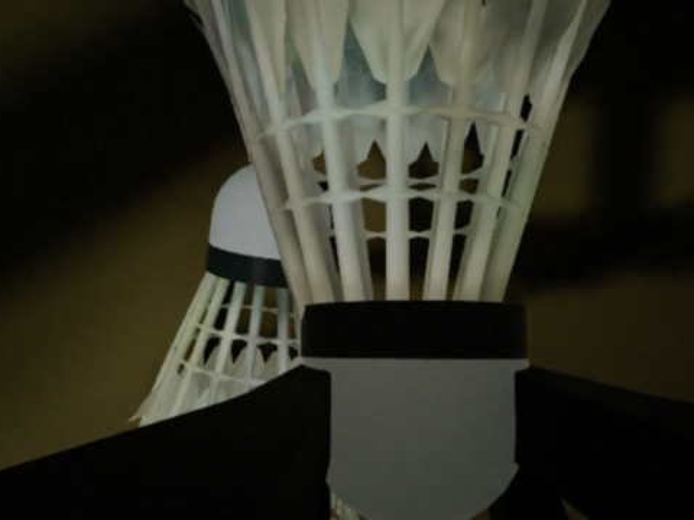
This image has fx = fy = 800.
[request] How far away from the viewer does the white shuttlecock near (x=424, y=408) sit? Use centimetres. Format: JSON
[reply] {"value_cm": 8.0}
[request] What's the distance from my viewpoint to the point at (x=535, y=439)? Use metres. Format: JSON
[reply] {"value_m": 0.077}
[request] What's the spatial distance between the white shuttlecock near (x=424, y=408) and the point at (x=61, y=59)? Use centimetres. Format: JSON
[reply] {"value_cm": 13.3}
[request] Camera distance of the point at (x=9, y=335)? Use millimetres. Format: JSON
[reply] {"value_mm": 202}
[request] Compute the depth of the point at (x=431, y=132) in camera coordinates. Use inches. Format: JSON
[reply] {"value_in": 4.6}
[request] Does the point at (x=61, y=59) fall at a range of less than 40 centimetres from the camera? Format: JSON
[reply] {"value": true}
